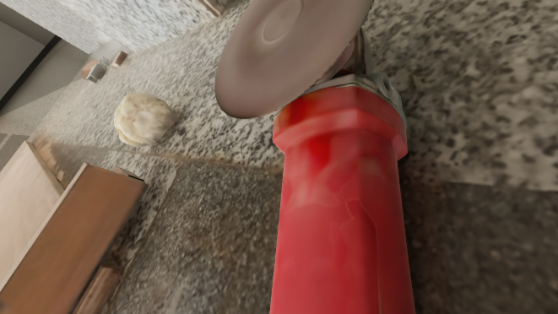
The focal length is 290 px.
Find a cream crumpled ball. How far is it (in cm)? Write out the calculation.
Location: (143, 127)
Endpoints: (127, 144), (156, 97)
Apparent size = √((156 − 127)² + (144 − 97)²) = 55 px
True size ≈ 8.3 cm
Depth = focal length × true size ÷ apparent size = 290 × 8.3 ÷ 55 = 43.8 cm
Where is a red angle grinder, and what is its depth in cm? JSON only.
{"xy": [328, 130], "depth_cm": 15.5}
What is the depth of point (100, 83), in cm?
101.9
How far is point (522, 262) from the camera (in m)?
0.14
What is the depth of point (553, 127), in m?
0.16
